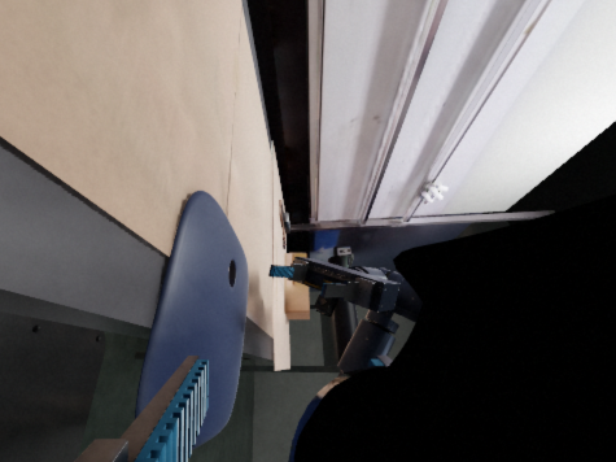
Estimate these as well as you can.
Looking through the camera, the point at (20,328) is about 33.9 centimeters away.
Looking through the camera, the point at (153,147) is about 16.6 centimeters away.
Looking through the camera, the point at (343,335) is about 117.6 centimeters away.
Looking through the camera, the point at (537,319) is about 1.7 centimeters away.
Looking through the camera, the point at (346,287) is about 39.0 centimeters away.
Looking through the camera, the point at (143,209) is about 15.1 centimeters away.
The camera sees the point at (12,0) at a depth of 7.9 centimeters.
